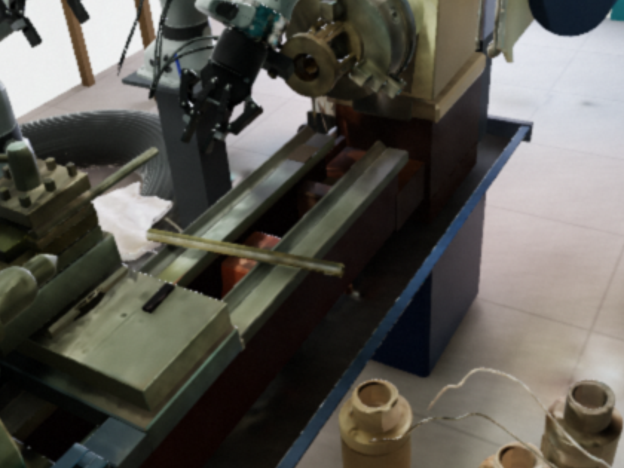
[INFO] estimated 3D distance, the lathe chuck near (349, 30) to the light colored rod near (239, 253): 1.6 feet
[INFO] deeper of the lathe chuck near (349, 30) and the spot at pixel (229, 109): the lathe chuck near (349, 30)
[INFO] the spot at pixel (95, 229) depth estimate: 3.6 feet
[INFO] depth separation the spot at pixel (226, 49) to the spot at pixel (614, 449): 0.7 feet
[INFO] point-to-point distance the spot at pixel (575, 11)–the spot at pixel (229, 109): 2.7 feet
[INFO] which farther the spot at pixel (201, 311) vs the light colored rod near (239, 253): the light colored rod near (239, 253)
